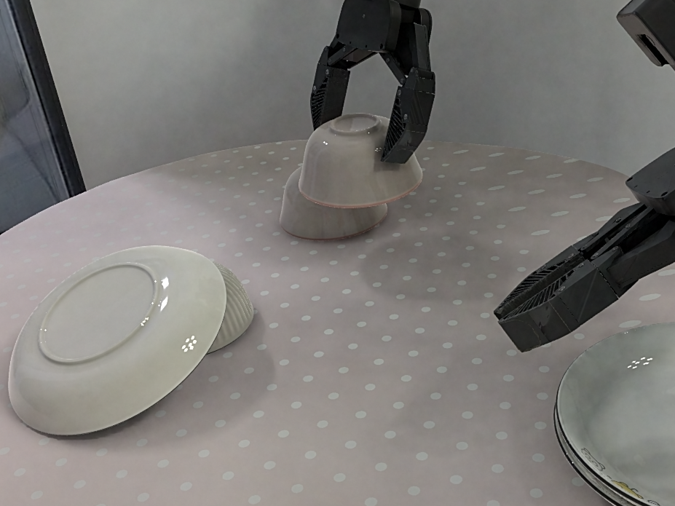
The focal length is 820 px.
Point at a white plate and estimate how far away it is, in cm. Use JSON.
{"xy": [105, 347], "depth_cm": 66.6}
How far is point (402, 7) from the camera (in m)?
0.751
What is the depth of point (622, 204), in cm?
90.2
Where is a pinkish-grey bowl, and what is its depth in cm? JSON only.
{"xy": [327, 162], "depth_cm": 77.9}
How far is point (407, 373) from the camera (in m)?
0.686
